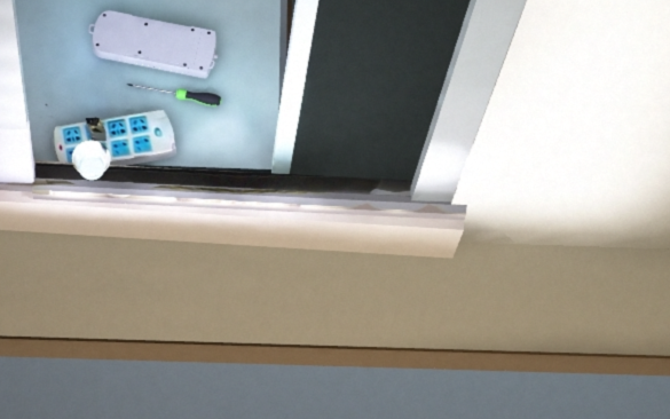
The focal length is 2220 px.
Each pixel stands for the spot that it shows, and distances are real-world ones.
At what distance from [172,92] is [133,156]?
0.545 ft

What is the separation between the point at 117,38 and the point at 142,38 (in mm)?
50

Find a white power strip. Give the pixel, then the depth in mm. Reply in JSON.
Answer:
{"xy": [167, 55], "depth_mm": 4396}

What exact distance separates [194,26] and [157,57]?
3.94 inches

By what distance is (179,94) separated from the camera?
4.385 metres

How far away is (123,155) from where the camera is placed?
14.158 ft

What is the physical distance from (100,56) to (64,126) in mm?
175

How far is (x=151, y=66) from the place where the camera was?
173.60 inches

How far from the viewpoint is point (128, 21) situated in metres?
4.415

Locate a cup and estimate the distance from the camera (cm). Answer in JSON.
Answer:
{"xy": [88, 159], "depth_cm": 419.5}

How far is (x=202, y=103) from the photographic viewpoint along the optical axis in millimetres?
4390

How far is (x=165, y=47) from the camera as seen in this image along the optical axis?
4.401 meters

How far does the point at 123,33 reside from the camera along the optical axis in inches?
173.40

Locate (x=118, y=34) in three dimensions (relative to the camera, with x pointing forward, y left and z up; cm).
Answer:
(440.3, 43.1, 34.8)

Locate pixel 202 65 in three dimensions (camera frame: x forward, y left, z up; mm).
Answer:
(4394, 264, 285)

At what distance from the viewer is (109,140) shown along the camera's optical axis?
432.4 cm
